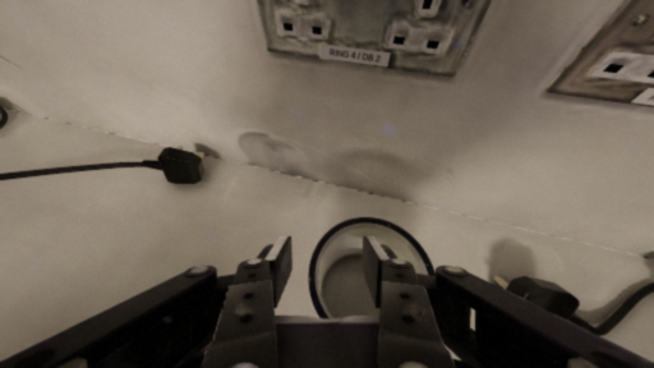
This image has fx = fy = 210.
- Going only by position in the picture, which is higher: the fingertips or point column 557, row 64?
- Point column 557, row 64
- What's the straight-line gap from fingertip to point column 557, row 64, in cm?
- 18.5 cm
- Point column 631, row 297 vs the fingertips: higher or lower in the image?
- Lower
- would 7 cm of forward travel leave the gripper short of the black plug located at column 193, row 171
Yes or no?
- Yes
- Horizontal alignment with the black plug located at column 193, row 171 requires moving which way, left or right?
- Left
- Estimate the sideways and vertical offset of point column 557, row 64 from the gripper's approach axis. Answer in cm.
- 14.4 cm right, 11.5 cm up
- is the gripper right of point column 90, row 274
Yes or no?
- Yes
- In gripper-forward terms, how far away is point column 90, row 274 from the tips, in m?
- 0.099 m
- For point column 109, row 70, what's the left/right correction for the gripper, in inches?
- 10.0 in left
